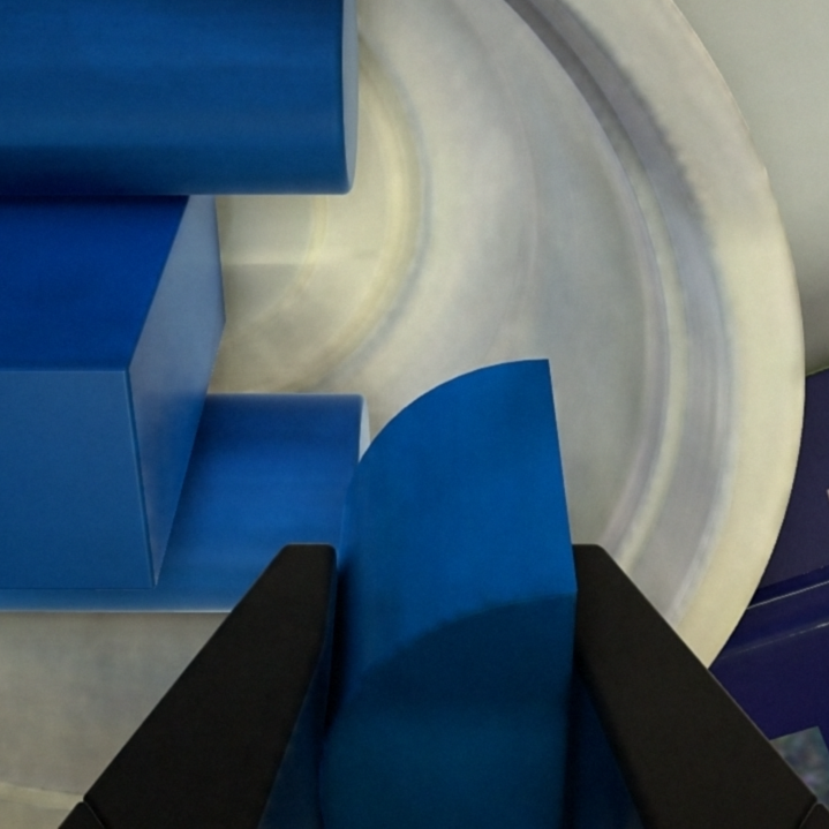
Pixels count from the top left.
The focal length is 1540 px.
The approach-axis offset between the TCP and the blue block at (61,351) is 38 millimetres.
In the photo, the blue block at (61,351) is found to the left of the gripper.
